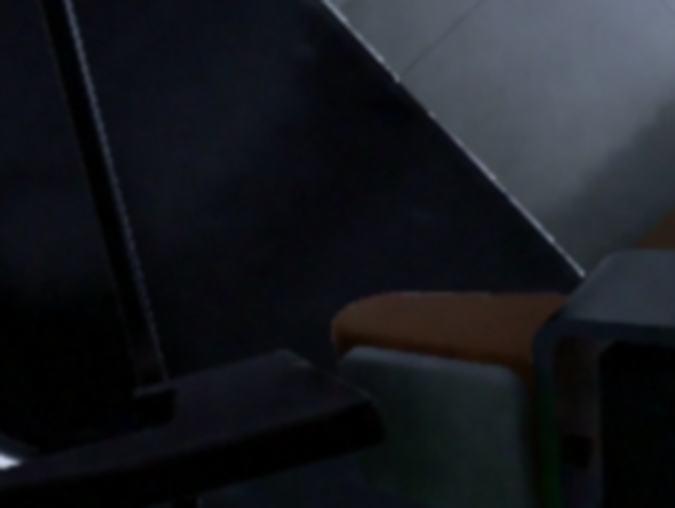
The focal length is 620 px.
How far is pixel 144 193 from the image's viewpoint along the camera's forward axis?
0.179m

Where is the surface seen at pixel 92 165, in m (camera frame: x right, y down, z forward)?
(-0.046, -0.016, 0.111)

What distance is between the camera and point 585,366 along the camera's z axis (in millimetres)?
81

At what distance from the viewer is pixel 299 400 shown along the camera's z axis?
77 millimetres

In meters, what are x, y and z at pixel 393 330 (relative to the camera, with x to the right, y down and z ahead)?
(0.006, 0.011, 0.087)

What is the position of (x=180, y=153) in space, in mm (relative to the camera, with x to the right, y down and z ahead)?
(-48, -29, 183)

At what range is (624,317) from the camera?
0.068m

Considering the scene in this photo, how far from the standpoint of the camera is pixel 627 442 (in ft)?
0.235

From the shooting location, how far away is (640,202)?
1.185 meters

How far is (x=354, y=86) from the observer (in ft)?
0.655

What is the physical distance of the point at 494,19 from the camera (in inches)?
45.84

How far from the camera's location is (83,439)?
164 millimetres
